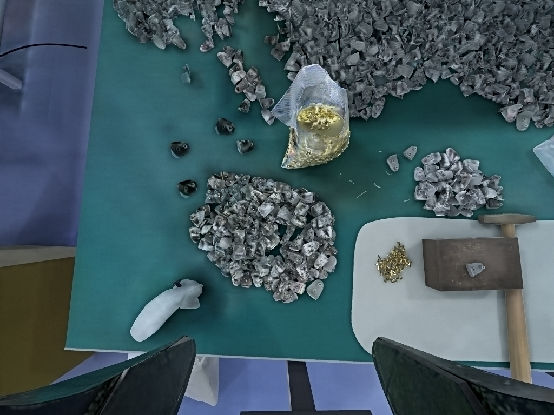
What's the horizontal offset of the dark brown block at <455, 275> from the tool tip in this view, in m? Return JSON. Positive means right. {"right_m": 0.269}
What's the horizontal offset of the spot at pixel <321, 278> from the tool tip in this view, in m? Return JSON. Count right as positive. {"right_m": 0.072}
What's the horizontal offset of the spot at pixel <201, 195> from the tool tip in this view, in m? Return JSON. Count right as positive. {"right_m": -0.135}
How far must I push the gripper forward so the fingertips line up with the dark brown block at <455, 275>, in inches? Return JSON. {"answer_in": 8.4}
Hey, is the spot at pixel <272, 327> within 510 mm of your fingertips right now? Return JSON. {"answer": true}
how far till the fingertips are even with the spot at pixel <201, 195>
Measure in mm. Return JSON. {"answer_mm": 314}
